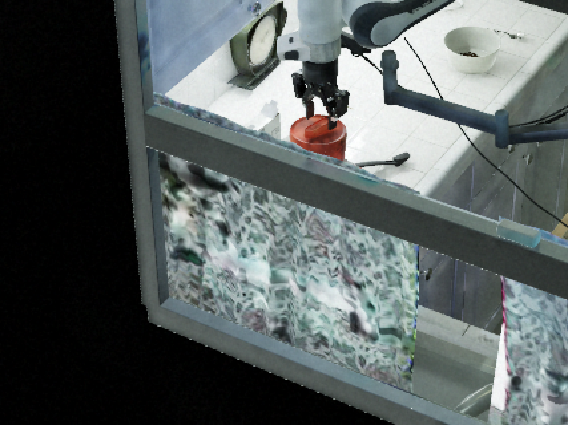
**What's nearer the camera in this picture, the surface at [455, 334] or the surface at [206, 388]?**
The surface at [206, 388].

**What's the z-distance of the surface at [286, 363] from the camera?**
About 2.64 m.

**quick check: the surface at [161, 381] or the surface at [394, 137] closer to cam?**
The surface at [161, 381].

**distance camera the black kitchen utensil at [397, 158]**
About 3.75 m.

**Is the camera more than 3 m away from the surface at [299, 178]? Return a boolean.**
False

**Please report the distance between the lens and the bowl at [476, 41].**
About 4.12 m.

